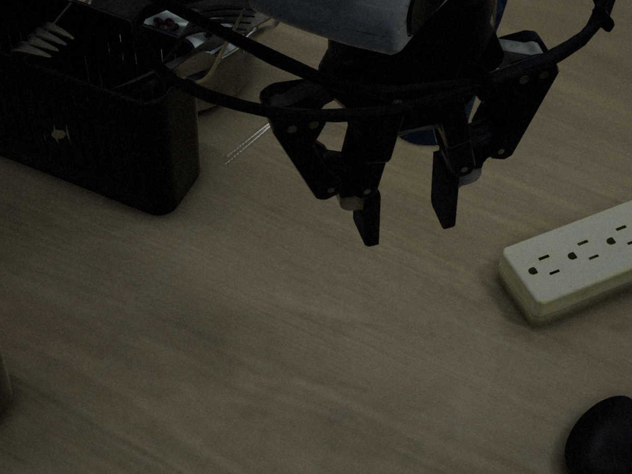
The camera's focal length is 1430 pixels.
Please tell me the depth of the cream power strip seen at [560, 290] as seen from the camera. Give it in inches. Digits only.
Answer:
34.4
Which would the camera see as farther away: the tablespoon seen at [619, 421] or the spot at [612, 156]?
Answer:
spot at [612, 156]
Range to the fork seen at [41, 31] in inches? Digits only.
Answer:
33.4
